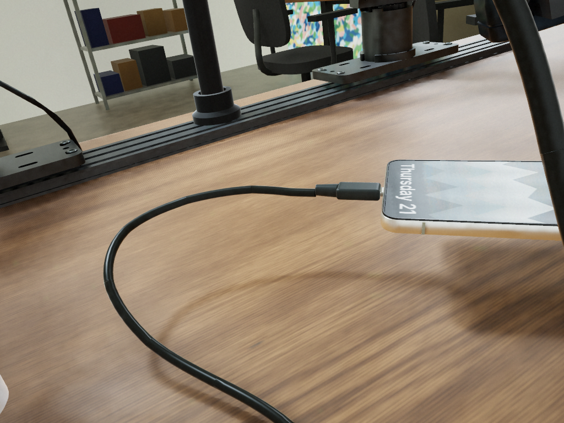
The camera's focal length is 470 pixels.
The z-distance from the camera to the small black plug at (345, 194) is 23.1 cm.
Out of the phone at (441, 206) and pixel (428, 22), closest to the camera is the phone at (441, 206).
Taking pixel (443, 349) as the reference, pixel (44, 288) is farther away by 8.3 cm.
Between pixel (268, 268) and pixel (173, 361), the one that lies farther from the camera is pixel (268, 268).
Relative to the camera, pixel (544, 367) sits at a depth of 17.9 cm.
The distance of the small black plug at (345, 194) from the phone at (441, 206) is about 4.7 cm.
From where the picture was taken, pixel (202, 375) is about 18.1 cm away.
